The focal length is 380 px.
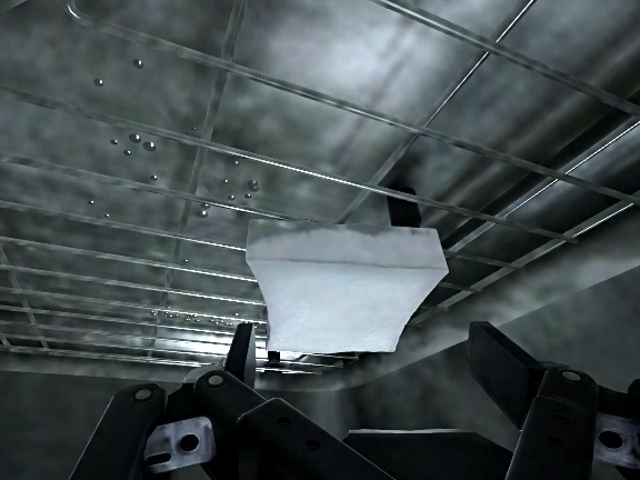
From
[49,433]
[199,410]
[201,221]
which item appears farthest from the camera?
[49,433]

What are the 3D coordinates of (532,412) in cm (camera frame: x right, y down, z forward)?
(4.8, 3.9, 9.0)

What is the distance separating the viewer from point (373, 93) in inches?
5.44

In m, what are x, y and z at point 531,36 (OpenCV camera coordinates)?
(0.066, -0.064, 0.125)

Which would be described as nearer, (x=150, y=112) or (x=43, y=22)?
(x=43, y=22)

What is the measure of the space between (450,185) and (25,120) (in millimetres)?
182

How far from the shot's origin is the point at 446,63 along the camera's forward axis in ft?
0.43

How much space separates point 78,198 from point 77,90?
65 mm

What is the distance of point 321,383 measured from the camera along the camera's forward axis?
36.3cm

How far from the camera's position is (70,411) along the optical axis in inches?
10.85

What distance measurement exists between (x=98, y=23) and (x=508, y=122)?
0.14 metres

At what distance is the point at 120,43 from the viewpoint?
0.379ft

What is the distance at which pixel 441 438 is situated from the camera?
0.297 feet

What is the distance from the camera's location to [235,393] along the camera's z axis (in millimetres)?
98

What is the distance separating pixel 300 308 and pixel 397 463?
92mm

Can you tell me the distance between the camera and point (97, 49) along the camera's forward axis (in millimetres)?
116
